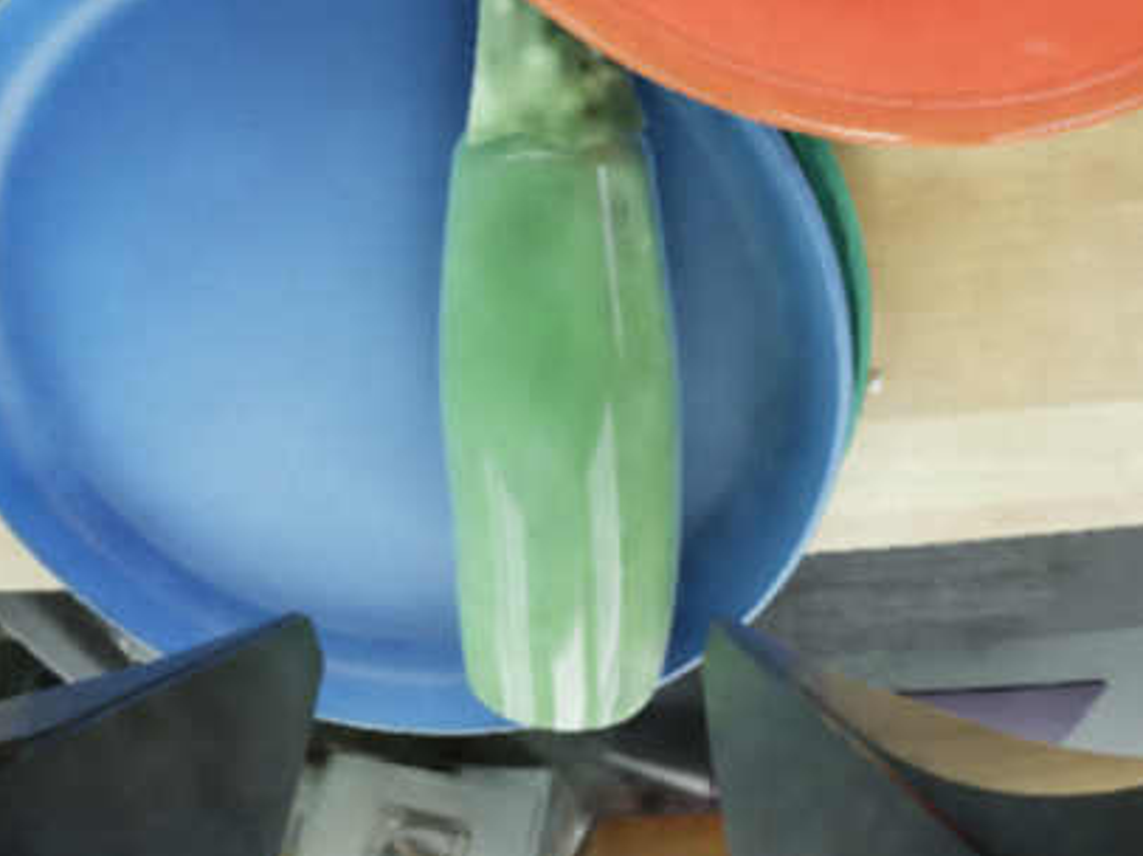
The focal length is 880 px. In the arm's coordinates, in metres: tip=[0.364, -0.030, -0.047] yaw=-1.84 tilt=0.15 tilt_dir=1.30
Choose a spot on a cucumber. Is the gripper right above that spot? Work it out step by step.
Cucumber: pixel (586, 215)
Spot straight below the gripper: (531, 546)
Gap right in the picture ≈ 0.006 m
Gap up in the picture ≈ 0.049 m
Picture right, in the arm's axes = (cos(yaw), sin(yaw)) = (cos(-1.84), sin(-1.84)) = (-0.266, -0.964)
Picture up, in the arm's axes = (-sin(yaw), cos(yaw)) = (0.964, -0.266)
Move = gap right × picture right + gap up × picture up = 0.006 × (-0.266, -0.964) + 0.049 × (0.964, -0.266) = (0.046, -0.019) m
New position = tip + move = (0.364, -0.030) + (0.046, -0.019) = (0.410, -0.049) m
Distance to move = √(0.046² + (-0.019)²) = 0.050 m
Lined up (within 0.02 m)? 0.050 ≥ 0.02, so no
